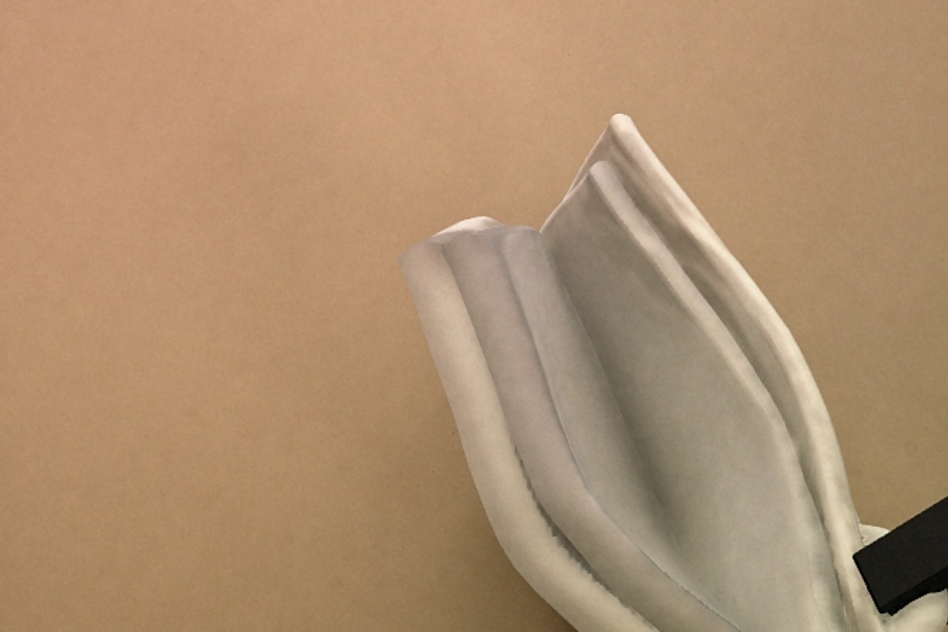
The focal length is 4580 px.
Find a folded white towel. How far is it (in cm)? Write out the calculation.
Location: (726, 484)
Edges: (525, 579), (818, 389)
Size in the image = sqrt((818 - 525)**2 + (579 - 389)**2) = 349 px
Actual size ~ 8.2 cm
Distance = focal length * actual size / size in the image = 4580 * 8.2 / 349 = 107.6 cm
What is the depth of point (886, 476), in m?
1.151
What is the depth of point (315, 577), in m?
1.140
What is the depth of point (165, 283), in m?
1.169
